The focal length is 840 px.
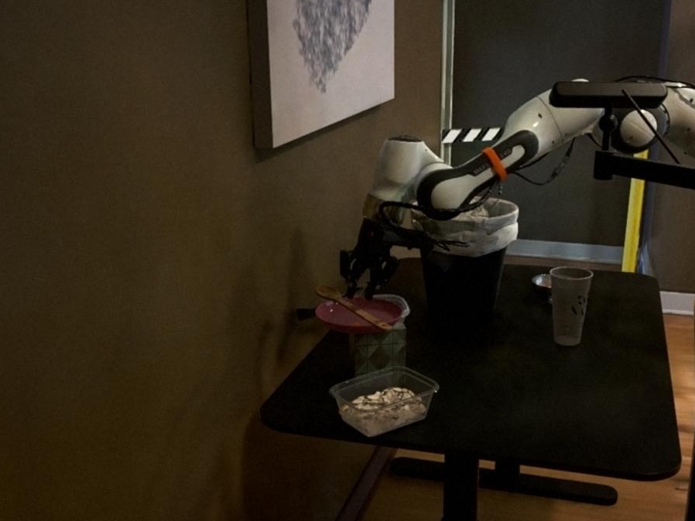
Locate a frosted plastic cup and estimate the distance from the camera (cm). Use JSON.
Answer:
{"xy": [576, 286], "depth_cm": 193.2}

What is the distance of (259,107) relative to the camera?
5.300ft

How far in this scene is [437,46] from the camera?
126.55 inches

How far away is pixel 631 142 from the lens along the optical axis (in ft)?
5.31

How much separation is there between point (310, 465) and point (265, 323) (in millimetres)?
528

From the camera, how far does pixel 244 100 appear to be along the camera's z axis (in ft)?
5.21

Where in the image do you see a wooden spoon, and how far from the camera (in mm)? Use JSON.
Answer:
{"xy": [324, 290], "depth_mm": 1915}

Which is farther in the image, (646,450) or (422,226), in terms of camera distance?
(422,226)

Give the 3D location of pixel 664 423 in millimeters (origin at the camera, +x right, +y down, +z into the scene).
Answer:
(608, 314, 1616)

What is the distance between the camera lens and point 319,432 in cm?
161.3

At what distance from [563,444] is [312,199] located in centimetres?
81.0

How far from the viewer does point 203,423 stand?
151.6 centimetres

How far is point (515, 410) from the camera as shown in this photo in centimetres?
167.9

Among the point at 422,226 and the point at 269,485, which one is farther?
the point at 422,226

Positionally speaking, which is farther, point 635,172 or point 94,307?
point 635,172

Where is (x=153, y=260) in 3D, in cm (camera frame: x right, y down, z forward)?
(-30.0, -0.1, 130.8)

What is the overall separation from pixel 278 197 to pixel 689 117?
83.7 centimetres

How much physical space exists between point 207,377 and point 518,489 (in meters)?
1.47

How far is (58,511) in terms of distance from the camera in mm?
1116
